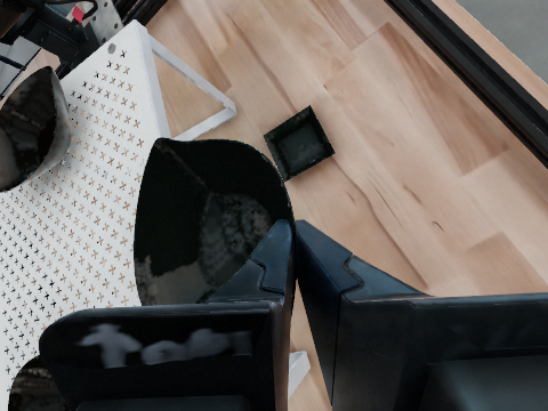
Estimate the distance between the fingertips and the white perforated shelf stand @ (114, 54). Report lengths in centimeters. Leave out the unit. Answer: 22.5
